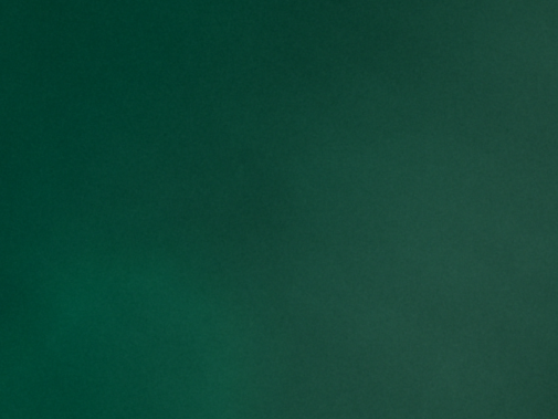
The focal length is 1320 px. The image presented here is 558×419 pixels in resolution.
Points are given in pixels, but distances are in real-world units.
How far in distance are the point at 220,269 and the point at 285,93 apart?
45mm

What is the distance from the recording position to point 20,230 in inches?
12.41

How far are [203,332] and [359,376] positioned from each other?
0.038 metres

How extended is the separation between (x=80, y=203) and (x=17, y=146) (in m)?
0.020

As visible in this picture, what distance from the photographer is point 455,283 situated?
0.277 meters

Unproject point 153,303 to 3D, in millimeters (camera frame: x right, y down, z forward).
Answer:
(-30, 22, 307)

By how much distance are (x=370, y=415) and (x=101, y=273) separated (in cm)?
7.2

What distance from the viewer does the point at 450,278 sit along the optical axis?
0.910ft

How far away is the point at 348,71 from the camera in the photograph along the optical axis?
27.2 centimetres

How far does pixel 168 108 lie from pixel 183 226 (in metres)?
0.027

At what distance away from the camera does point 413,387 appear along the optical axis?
0.947 ft

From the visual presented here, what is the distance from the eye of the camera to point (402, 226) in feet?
0.911

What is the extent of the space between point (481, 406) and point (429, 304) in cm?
2.5

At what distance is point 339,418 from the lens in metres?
0.298

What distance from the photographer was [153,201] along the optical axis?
0.299 meters

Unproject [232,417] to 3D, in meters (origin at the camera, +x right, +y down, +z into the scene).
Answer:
(-0.011, 0.049, 0.309)

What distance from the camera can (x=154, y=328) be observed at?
1.016 feet

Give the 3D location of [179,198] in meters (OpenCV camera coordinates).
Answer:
(-0.022, -0.002, 0.296)
